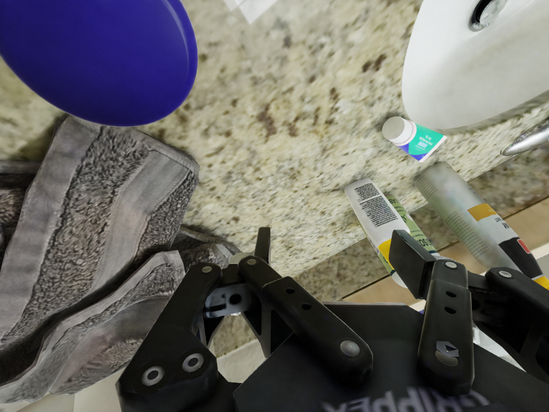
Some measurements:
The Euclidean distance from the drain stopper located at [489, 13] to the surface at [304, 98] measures 14.5 in.
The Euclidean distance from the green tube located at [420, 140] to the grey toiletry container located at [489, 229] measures 5.5 in.
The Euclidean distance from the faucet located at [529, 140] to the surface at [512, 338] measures 16.4 in.
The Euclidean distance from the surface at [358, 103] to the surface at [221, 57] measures 5.2 in.
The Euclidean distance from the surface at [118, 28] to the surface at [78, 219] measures 7.0 in.
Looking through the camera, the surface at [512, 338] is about 4.2 in away.
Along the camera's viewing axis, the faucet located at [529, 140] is 15.1 in out.
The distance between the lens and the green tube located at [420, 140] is 11.4 in.
